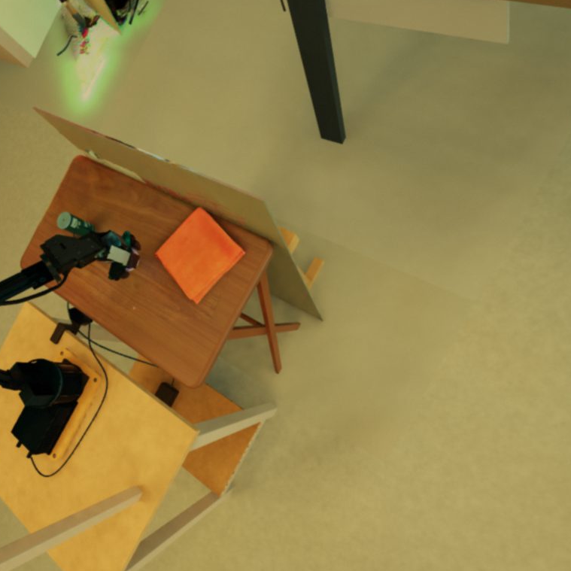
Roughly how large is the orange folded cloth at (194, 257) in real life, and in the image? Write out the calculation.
Physical span ≈ 14.4 cm
Opposite edges: (174, 279), (221, 229)
Span in the image = sqrt((221 - 174)^2 + (279 - 229)^2) = 69 px
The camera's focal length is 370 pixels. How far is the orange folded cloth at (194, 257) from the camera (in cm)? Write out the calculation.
Distance from the camera = focal length * physical span / span in the image = 370 * 14.4 / 69 = 77.2 cm
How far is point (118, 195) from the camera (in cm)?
87.0
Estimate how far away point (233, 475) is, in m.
1.26
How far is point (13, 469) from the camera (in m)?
0.87
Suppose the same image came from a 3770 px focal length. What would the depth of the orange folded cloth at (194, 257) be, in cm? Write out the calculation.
Distance from the camera = focal length * physical span / span in the image = 3770 * 14.4 / 69 = 786.8 cm
